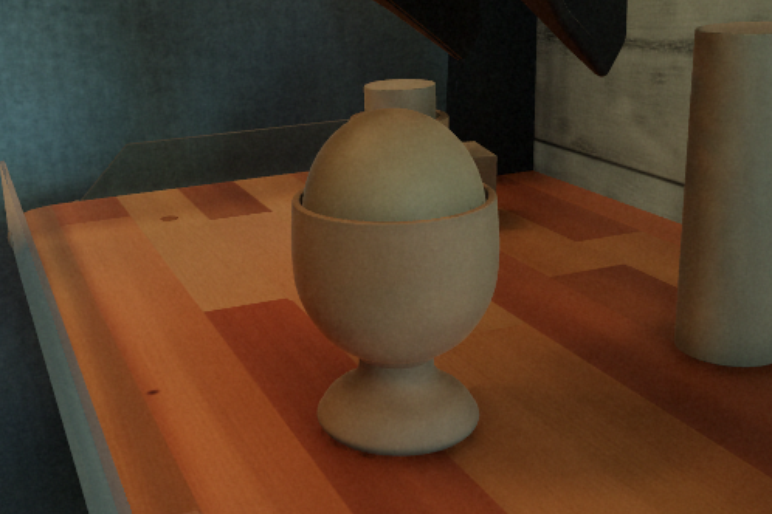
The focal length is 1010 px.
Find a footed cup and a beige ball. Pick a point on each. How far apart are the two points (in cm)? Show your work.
Footed cup: at (377, 313), depth: about 22.4 cm
Beige ball: at (343, 181), depth: about 22.4 cm
Gap in the image plane: about 3.0 cm
Depth gap = 22.4 - 22.4 = 0.0 cm
Straight-line distance = sqrt(gap in the image plane^2 + depth gap^2) = sqrt(3.0^2 + 0.0^2) = 3.0 cm
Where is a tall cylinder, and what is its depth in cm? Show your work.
Pixel: (752, 87)
Edges: (728, 366), (757, 21)
Apparent size = sqrt((757 - 728)^2 + (366 - 21)^2) = 346 px
Real size: about 9.1 cm
Distance = focal length * real size / apparent size = 1010 * 9.1 / 346 = 26.6 cm
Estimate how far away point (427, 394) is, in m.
0.24
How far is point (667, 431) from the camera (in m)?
0.24
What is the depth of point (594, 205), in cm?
43.2
